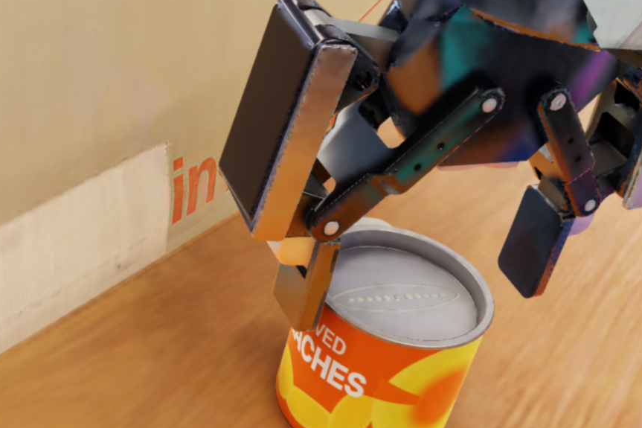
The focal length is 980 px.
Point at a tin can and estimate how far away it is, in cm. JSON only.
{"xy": [325, 402], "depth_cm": 32.3}
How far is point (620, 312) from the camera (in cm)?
46.0
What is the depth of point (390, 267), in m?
0.35
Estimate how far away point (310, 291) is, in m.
0.29
